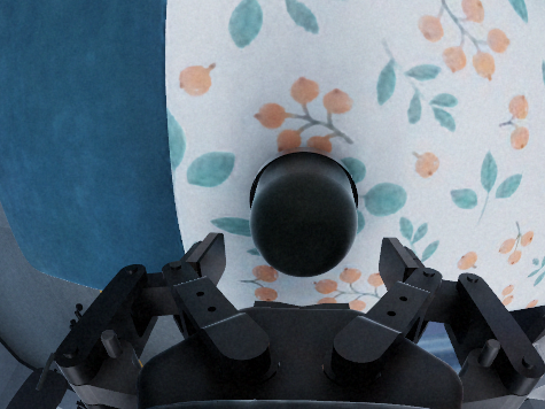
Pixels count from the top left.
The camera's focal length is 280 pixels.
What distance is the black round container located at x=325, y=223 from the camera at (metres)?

Along the camera's viewing axis, the black round container located at x=325, y=223 is 0.153 m out.

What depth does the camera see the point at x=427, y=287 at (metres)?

From where the picture was taken, the point at x=427, y=287 is about 0.085 m away.

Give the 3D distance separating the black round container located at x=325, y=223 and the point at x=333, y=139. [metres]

The direct distance between the black round container located at x=325, y=223 and the point at x=333, y=139 works out to 0.077 m.

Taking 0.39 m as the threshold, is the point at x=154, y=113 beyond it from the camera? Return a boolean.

False

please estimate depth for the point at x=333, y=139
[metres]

The point at x=333, y=139 appears at a camera distance of 0.199 m.

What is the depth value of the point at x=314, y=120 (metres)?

The camera sees the point at x=314, y=120 at a depth of 0.194 m.

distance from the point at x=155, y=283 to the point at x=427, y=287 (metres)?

The segment joining the point at x=155, y=283 and the point at x=427, y=287 has a length of 0.104 m.

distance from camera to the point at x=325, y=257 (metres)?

Along the camera's viewing axis, the point at x=325, y=257 is 0.163 m out.

